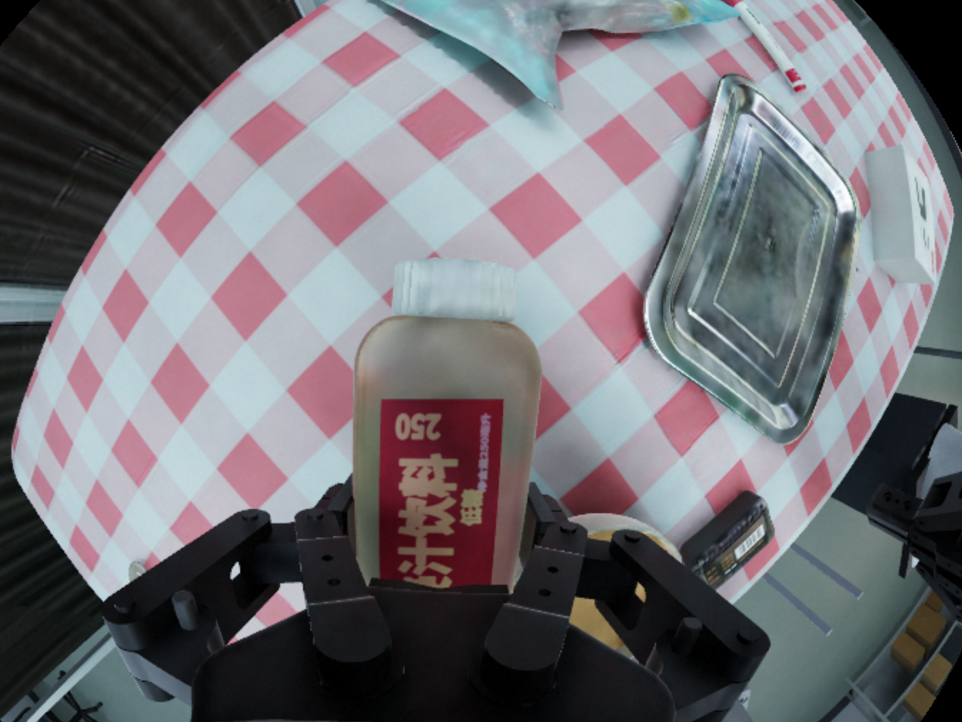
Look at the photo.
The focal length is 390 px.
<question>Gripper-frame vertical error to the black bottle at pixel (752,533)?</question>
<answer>Down by 6.4 centimeters.</answer>
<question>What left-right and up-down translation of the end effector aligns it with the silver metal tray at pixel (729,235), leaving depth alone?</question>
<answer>Right by 19.2 centimeters, up by 14.0 centimeters.</answer>
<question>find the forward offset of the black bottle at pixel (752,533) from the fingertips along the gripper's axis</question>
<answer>5.2 centimeters.</answer>
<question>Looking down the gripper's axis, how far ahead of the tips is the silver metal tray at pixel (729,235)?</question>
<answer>7.9 centimeters.</answer>
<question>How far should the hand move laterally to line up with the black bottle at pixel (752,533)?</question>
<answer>Right by 21.8 centimeters.</answer>
